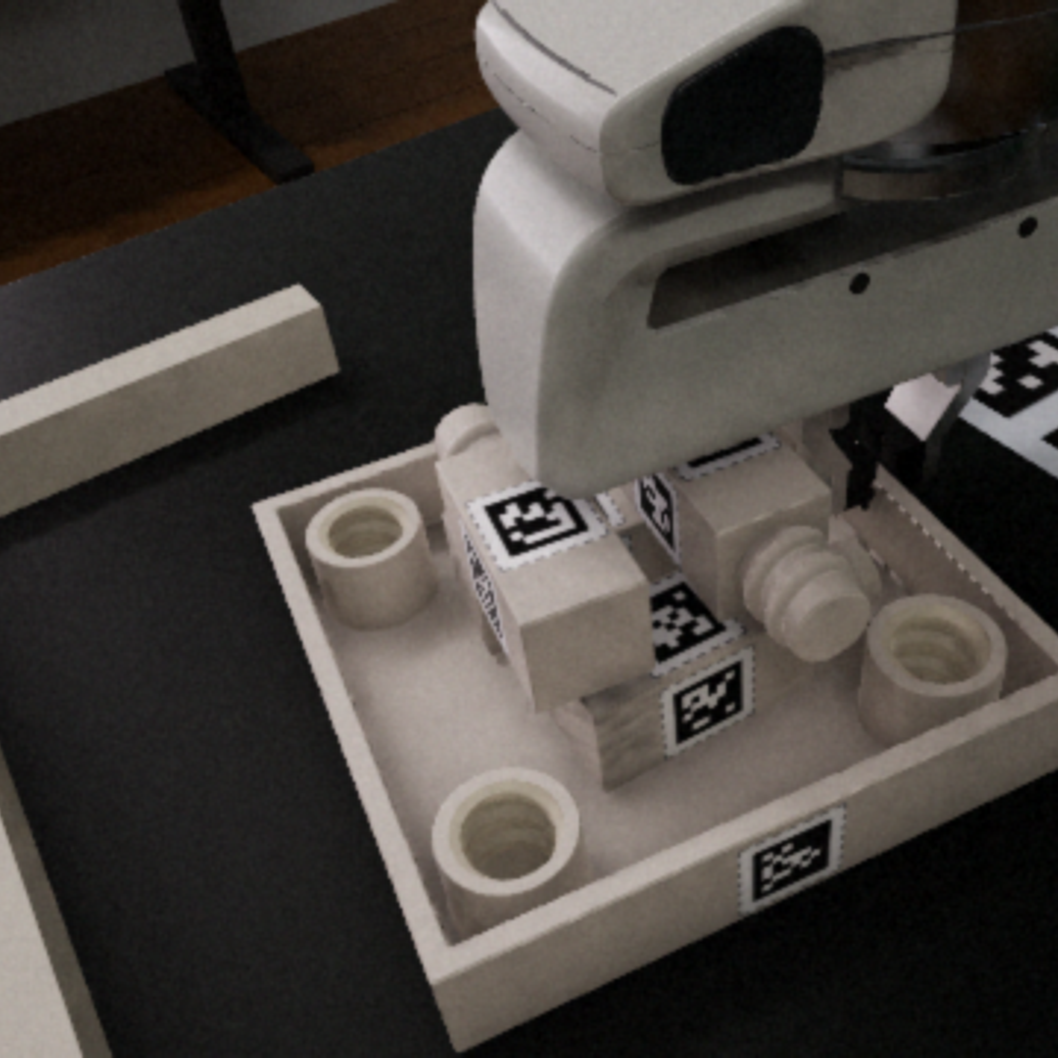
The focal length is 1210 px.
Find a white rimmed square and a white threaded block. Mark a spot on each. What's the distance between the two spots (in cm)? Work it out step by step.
White rimmed square: pixel (765, 821), depth ≈ 25.6 cm
White threaded block: pixel (712, 530), depth ≈ 27.3 cm
Difference across the image ≈ 6.2 cm
Depth difference = 27.3 - 25.6 = 1.7 cm
Total distance = √(difference across the image² + depth difference²) = √(6.2² + 1.7²) = 6.4 cm
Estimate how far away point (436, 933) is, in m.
0.244
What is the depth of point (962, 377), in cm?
31.5
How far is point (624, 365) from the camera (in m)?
0.256
